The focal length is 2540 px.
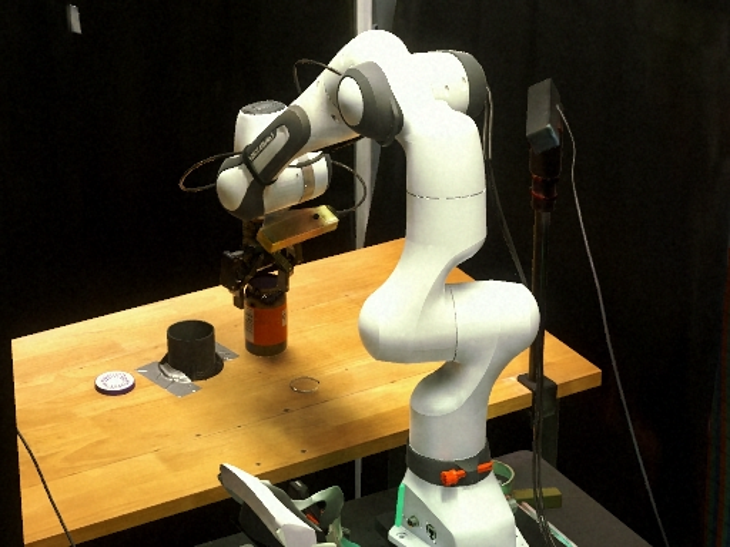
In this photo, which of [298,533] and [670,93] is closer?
[298,533]

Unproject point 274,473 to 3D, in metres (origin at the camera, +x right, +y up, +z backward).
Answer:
(-0.141, -0.311, -3.948)

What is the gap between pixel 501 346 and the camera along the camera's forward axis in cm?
355.4

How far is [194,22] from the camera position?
4.563m

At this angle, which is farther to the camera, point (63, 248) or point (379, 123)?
point (63, 248)

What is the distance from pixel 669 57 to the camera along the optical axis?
411.9 cm

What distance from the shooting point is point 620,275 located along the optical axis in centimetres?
436.7

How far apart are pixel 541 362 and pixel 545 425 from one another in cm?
64.7

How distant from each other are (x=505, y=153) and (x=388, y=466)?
2.527ft

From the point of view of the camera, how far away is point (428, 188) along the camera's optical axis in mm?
3483

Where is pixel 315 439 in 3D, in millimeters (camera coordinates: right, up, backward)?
(-78, -263, -4026)

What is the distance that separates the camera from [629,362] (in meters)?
4.410

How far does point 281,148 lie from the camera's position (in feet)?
12.235

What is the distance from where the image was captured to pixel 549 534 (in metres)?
3.644

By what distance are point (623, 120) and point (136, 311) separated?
906 mm

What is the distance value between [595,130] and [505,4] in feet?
0.935

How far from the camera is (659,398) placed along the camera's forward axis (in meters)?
4.386

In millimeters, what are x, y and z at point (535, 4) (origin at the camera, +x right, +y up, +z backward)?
(289, 456, -4309)

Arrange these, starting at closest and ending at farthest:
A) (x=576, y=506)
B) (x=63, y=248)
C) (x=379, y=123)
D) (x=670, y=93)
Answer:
(x=379, y=123) → (x=576, y=506) → (x=670, y=93) → (x=63, y=248)

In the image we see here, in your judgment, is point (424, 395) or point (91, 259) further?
point (91, 259)

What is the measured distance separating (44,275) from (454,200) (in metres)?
1.296

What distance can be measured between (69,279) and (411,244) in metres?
1.214

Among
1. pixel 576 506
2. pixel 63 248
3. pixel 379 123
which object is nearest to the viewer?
pixel 379 123
